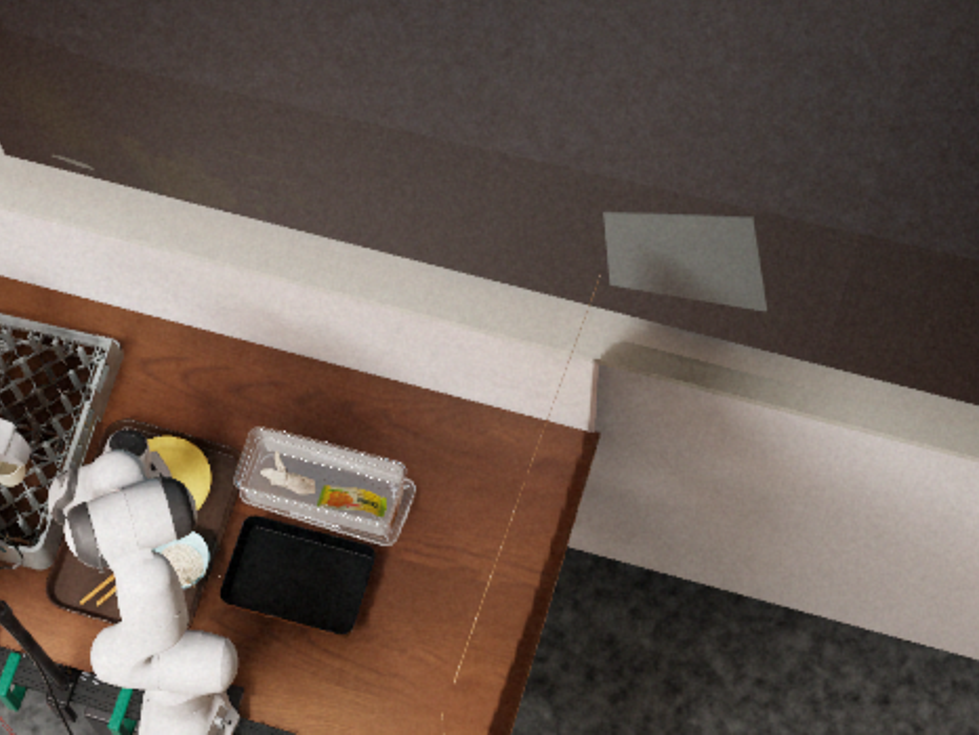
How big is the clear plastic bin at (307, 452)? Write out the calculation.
Actual size ≈ 32.7 cm
Edge pixels: (239, 459), (401, 501)
Size in the image = √((401 − 239)² + (501 − 459)²) = 167 px
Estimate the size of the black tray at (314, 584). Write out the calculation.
Actual size ≈ 26.4 cm
Edge pixels: (231, 557), (363, 593)
Size in the image = √((363 − 231)² + (593 − 557)²) = 137 px
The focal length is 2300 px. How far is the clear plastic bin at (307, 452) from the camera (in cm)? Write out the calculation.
Distance = focal length × actual size / size in the image = 2300 × 32.7 / 167 = 450.4 cm
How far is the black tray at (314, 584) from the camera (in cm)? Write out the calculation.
Distance = focal length × actual size / size in the image = 2300 × 26.4 / 137 = 443.2 cm
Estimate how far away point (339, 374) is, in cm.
459.1
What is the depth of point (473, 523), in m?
4.446
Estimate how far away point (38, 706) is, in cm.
515.2
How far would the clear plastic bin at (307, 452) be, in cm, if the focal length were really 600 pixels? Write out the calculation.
Distance = focal length × actual size / size in the image = 600 × 32.7 / 167 = 117.5 cm
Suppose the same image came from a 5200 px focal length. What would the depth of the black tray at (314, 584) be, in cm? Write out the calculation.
Distance = focal length × actual size / size in the image = 5200 × 26.4 / 137 = 1002.0 cm
